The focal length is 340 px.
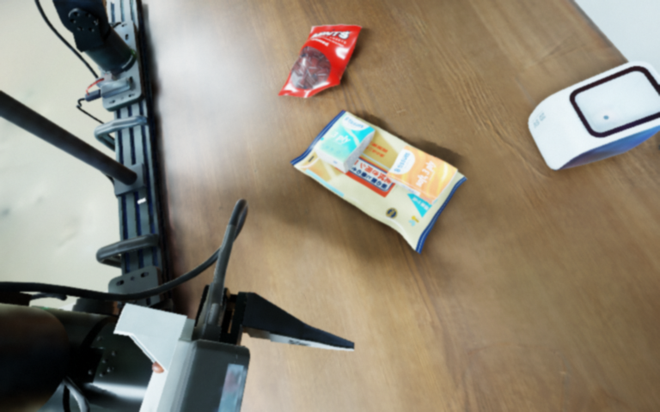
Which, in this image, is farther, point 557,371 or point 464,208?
point 464,208

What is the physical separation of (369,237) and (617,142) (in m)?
0.316

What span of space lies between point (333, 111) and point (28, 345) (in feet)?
1.551

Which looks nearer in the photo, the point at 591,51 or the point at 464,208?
the point at 464,208

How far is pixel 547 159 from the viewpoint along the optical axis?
45.5 centimetres

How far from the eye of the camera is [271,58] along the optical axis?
606 mm

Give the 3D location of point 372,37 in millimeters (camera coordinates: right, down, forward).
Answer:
(75, -296, 590)

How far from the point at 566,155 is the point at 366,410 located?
1.291 feet

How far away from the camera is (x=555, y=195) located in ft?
1.465

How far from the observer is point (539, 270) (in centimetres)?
41.6

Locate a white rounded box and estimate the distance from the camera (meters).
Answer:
(618, 124), 0.424 meters

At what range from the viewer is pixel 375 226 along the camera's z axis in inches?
18.34

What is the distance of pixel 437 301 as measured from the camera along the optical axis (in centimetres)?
42.0

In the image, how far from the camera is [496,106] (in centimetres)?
50.6

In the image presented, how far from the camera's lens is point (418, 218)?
0.434 meters

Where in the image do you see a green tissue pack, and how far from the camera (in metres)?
[333,148], 0.457 metres

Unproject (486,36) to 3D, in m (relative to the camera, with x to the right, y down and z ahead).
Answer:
(0.259, -0.281, 0.556)

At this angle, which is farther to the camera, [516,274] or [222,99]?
[222,99]

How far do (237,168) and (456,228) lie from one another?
0.338 meters
